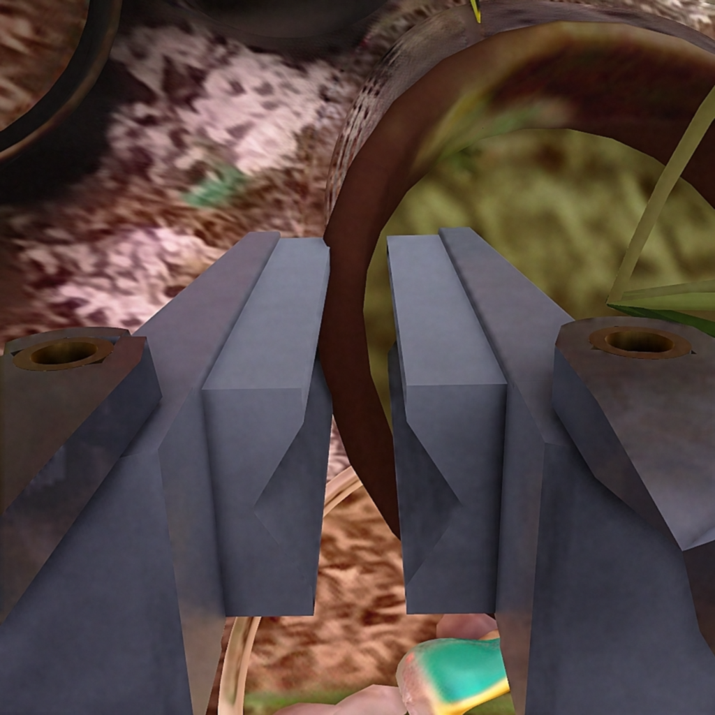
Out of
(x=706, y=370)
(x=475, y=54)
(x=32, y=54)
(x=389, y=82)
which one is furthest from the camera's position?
(x=389, y=82)

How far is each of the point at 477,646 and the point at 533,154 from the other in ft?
0.567

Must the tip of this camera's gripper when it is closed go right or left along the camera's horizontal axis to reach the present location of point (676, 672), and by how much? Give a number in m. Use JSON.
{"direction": "right", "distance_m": 0.020}

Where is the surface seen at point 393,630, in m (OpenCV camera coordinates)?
(0.012, 0.094, 0.254)

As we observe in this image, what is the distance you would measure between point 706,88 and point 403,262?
0.069 meters

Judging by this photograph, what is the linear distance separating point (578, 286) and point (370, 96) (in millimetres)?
333

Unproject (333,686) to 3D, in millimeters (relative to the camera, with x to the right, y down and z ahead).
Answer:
(-8, 110, 248)

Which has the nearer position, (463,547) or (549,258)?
(463,547)

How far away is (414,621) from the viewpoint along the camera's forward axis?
25.6 centimetres

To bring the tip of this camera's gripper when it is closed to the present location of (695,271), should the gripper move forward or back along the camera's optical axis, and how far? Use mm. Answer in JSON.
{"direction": "forward", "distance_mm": 27}

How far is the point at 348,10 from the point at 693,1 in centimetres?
24.7

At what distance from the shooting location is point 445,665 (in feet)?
0.788

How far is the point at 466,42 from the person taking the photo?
44.3 centimetres

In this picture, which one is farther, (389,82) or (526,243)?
(389,82)

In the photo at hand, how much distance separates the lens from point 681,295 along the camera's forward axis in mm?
108

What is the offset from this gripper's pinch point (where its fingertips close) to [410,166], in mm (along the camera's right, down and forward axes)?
(8, -22, 5)

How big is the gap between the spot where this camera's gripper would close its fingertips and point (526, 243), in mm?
38

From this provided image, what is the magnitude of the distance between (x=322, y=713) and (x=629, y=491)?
23.5 cm

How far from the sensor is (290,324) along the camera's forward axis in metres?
0.070

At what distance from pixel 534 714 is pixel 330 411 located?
0.166 feet

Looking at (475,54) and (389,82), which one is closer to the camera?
(475,54)

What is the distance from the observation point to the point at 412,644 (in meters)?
0.254

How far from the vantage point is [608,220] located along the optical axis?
0.134 metres

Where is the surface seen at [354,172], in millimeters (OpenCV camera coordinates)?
(0, -26, 103)

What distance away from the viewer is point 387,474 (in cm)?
9.6

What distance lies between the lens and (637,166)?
137mm

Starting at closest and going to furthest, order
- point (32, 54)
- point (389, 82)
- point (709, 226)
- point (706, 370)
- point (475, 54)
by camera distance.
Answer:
point (706, 370), point (475, 54), point (709, 226), point (32, 54), point (389, 82)
